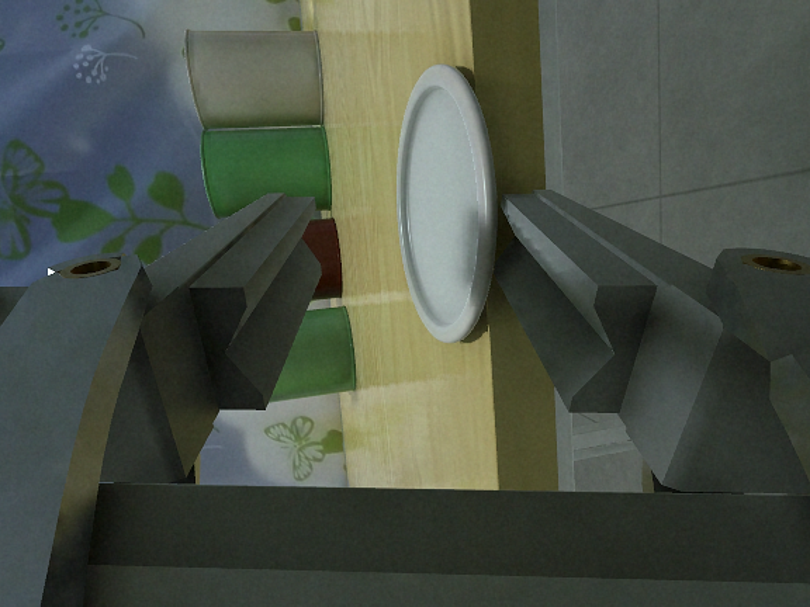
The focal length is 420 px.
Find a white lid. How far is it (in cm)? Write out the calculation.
Pixel: (450, 177)
Endpoints: (447, 64), (447, 342)
Size in pixels = 342 - 64 = 278 px
Real size: about 8.0 cm
Depth = focal length * real size / size in pixels = 420 * 8.0 / 278 = 12.1 cm
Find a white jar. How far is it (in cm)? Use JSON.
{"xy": [263, 63], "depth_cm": 45.2}
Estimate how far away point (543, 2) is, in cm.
14.7
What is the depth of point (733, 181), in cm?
76.6
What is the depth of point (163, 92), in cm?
61.5
